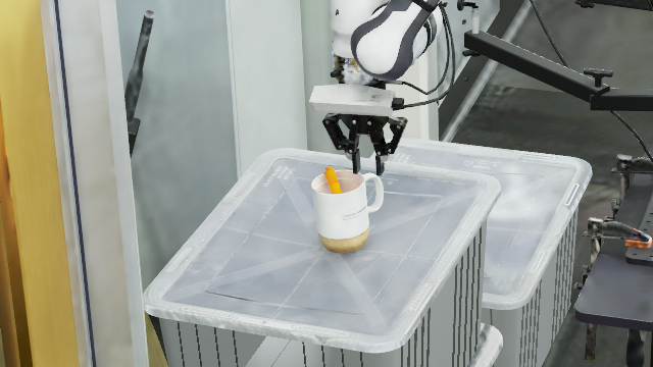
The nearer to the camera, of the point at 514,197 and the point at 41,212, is the point at 41,212.
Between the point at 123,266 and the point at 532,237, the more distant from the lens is the point at 532,237.
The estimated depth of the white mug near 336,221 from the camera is 3.85m.
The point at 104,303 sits 3.58m from the camera.
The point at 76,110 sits 3.43m from the camera.
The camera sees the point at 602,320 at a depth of 3.43m.
